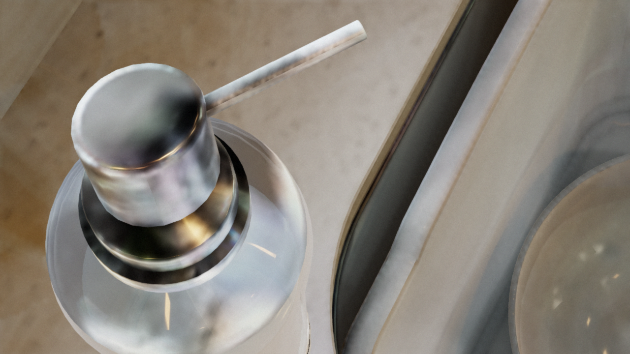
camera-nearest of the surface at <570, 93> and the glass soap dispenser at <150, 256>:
The glass soap dispenser at <150, 256>.
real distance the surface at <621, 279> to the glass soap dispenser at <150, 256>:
422 mm.
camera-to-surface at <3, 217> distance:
475 mm.
